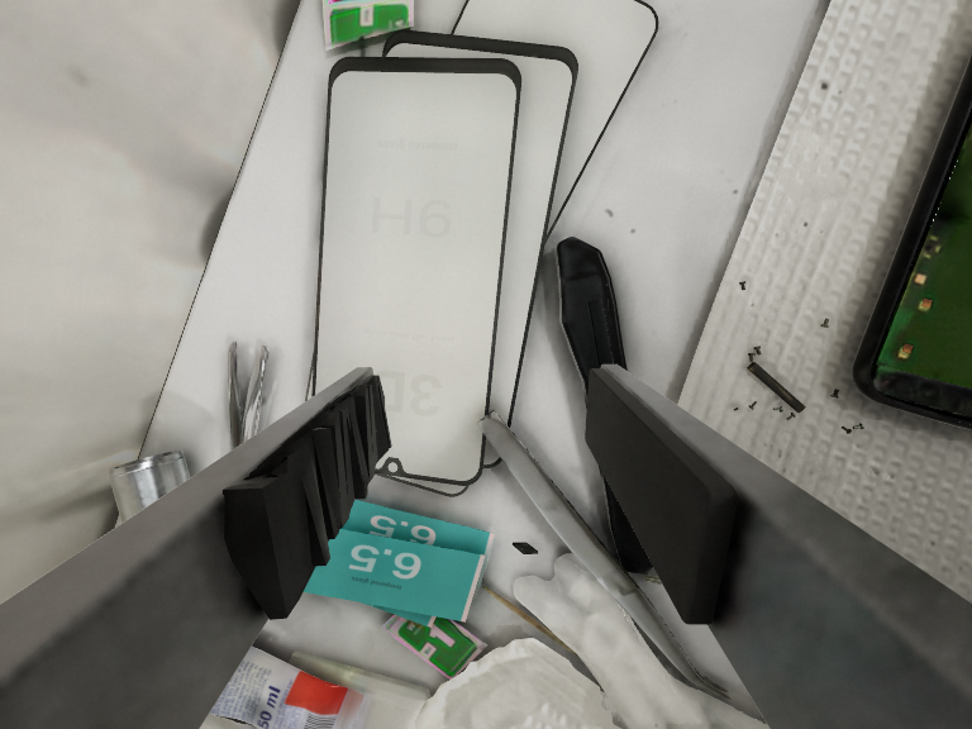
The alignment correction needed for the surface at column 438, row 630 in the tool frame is 2.1 cm to the left and 11.5 cm down.
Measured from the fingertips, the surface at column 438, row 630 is 12.1 cm away.
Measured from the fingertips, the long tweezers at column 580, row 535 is 7.6 cm away.
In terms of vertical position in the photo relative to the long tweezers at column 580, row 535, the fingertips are further up.
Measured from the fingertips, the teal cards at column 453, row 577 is 9.3 cm away.
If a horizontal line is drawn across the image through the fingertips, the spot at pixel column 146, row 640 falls below it.
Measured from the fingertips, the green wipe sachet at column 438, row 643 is 12.6 cm away.
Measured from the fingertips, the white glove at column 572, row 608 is 10.1 cm away.
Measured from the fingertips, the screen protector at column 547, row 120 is 10.5 cm away.
